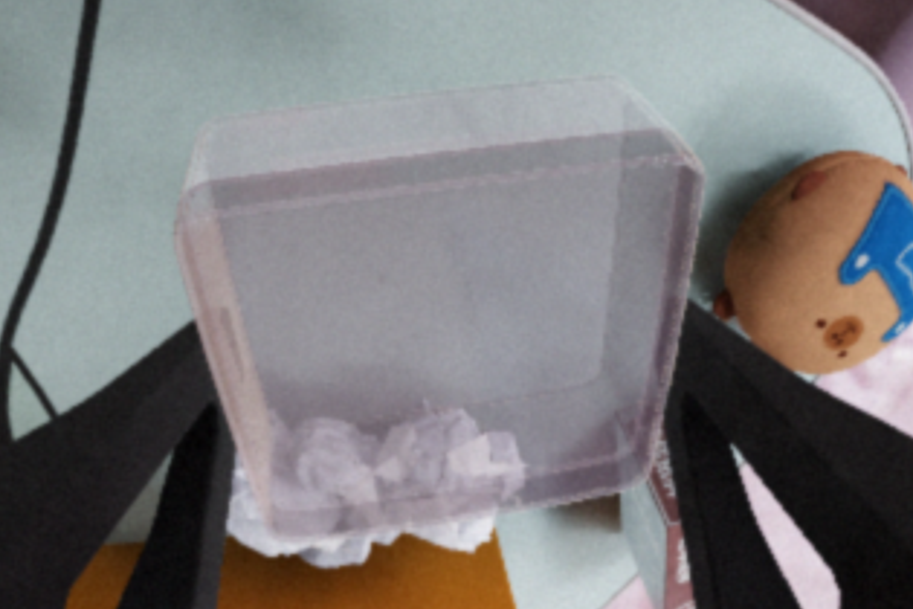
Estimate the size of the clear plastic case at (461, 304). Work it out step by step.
True size: about 6.3 cm
Endpoints: (200, 337), (689, 276)
Size in the image = sqrt((689 - 200)^2 + (337 - 276)^2) = 493 px
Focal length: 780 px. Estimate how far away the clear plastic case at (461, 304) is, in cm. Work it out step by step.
Depth = focal length * true size / size in the image = 780 * 6.3 / 493 = 10.0 cm
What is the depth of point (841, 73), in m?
0.16
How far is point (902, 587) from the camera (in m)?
0.05
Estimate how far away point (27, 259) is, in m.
0.15
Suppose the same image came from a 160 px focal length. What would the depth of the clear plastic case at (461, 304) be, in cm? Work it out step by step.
Depth = focal length * true size / size in the image = 160 * 6.3 / 493 = 2.0 cm
